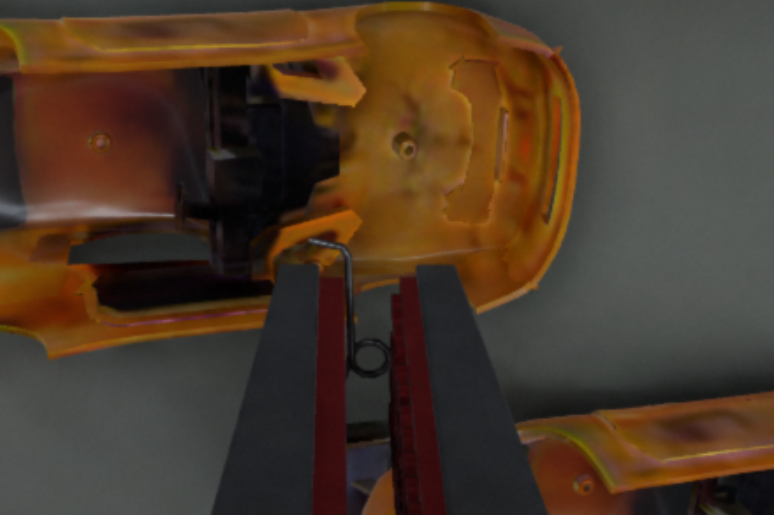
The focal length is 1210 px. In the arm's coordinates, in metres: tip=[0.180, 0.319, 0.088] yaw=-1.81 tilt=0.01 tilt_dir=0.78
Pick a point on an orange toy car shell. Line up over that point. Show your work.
Orange toy car shell: pixel (34, 171)
Spot straight below the gripper: (359, 134)
Offset right in the image ≈ -0.058 m
Offset up in the image ≈ -0.006 m
Image right, in the arm's axes = (cos(yaw), sin(yaw)) = (cos(-1.81), sin(-1.81)) = (-0.237, -0.972)
Image up, in the arm's axes = (-sin(yaw), cos(yaw)) = (0.972, -0.237)
Move = offset right × image right + offset up × image up = -0.058 × (-0.237, -0.972) + (-0.006) × (0.972, -0.237) = (0.008, 0.058) m
New position = tip + move = (0.180, 0.319) + (0.008, 0.058) = (0.188, 0.377) m
Distance to move = √(0.008² + 0.058²) = 0.059 m
Lined up before moving (within 0.02 m)? 0.059 ≥ 0.02, so no
